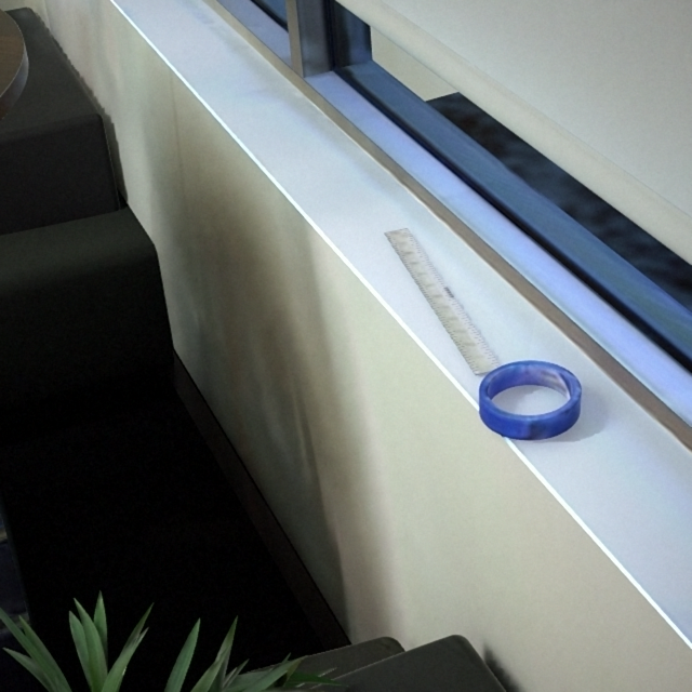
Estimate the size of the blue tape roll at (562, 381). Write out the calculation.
Actual size: about 9.5 cm
Edge pixels: (479, 400), (581, 400)
Apparent size = 581 - 479 = 102 px
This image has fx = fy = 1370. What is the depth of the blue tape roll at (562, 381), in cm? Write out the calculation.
Distance from the camera = focal length * actual size / apparent size = 1370 * 9.5 / 102 = 127.6 cm
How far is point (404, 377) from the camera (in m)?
1.499
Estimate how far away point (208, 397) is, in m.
2.581
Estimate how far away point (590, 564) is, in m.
1.183
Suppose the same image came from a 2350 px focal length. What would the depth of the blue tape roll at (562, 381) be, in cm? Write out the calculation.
Distance from the camera = focal length * actual size / apparent size = 2350 * 9.5 / 102 = 218.9 cm
